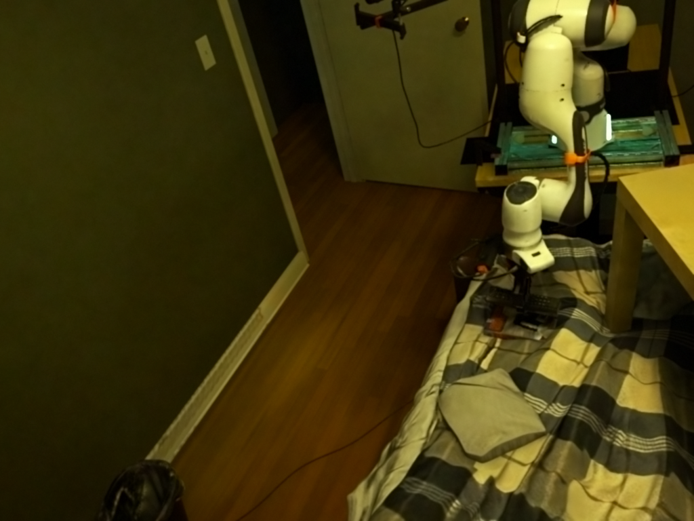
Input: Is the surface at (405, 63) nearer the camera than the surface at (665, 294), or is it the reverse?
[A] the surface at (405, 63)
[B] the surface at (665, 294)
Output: [B]
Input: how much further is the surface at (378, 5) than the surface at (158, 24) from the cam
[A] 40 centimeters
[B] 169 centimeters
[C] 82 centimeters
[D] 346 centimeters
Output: [C]
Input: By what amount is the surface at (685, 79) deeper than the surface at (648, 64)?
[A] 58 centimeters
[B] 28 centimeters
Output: [A]
